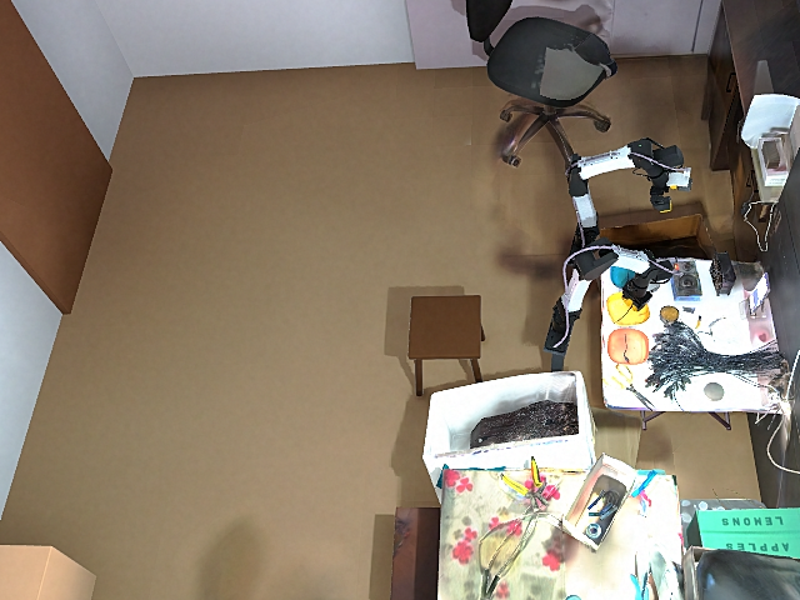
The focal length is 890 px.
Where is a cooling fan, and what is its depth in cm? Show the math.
Position in the image: (723, 275)
Edge pixels: (716, 252), (729, 294)
Span in the image = √((729 - 716)² + (294 - 252)²) = 44 px
Actual span ≈ 16.0 cm
Depth = focal length × actual span / span in the image = 890 × 16.0 / 44 = 323.6 cm
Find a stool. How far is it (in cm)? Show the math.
Position in the image: (456, 320)
Edge pixels: (408, 346), (481, 344)
Span in the image = √((481 - 408)² + (346 - 344)²) = 73 px
Actual span ≈ 28.0 cm
Depth = focal length × actual span / span in the image = 890 × 28.0 / 73 = 341.4 cm
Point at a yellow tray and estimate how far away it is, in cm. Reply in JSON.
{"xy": [618, 306], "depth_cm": 322.4}
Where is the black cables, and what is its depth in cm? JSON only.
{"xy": [525, 411], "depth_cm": 329.4}
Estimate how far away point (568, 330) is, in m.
3.060
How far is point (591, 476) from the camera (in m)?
2.847
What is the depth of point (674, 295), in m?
3.204
